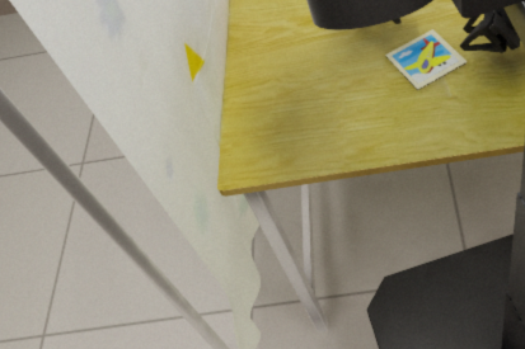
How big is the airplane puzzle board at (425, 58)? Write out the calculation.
True size: about 11.1 cm
Edges: (400, 73), (450, 45)
Size in the image = sqrt((450 - 400)^2 + (73 - 45)^2) = 57 px
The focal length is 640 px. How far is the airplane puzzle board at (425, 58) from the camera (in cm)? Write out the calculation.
Distance from the camera = focal length * true size / size in the image = 640 * 11.1 / 57 = 124.6 cm
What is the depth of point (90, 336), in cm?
178.3
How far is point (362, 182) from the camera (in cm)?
195.4
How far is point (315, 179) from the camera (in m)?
1.09
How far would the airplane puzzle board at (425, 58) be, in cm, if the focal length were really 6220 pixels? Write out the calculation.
Distance from the camera = focal length * true size / size in the image = 6220 * 11.1 / 57 = 1211.3 cm
